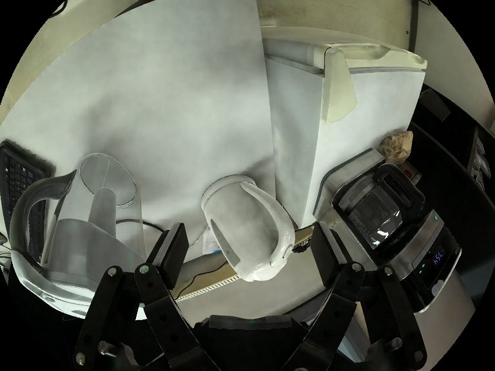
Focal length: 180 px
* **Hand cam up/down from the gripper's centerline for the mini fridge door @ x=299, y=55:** up
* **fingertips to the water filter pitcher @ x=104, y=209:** 8 inches
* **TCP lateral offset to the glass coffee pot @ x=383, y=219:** 11 inches to the right
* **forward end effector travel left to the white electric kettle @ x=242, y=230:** 7 inches
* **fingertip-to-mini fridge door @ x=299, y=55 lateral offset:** 3 inches to the right
